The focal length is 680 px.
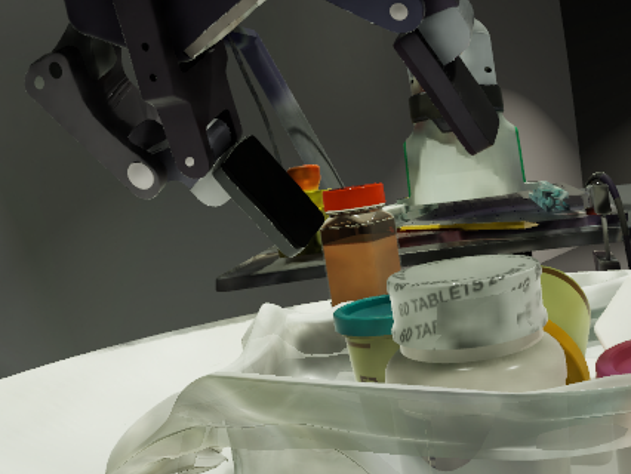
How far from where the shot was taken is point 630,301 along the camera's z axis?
243 millimetres

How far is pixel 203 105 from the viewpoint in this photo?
0.199m

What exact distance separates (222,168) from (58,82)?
0.060m

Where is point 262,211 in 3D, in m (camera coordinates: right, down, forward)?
(-0.016, -0.008, 0.208)

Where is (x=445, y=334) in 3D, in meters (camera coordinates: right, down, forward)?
(0.029, 0.022, 0.150)

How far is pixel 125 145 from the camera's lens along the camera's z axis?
20.8 cm

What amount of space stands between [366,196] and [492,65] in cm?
44.3

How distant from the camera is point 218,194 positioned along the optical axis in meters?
0.214

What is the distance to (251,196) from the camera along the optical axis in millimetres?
206

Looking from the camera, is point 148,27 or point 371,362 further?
point 371,362

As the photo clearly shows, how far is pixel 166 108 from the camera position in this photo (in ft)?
0.641

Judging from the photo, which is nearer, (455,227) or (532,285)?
(532,285)

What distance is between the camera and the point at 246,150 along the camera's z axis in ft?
0.702

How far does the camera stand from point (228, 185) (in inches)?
8.17

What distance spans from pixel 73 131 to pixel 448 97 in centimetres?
11.8

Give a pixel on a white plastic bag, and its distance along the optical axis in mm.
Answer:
(591, 459), 135 mm

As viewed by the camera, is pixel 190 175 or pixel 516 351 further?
pixel 190 175

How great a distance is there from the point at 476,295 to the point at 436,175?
68.9 centimetres
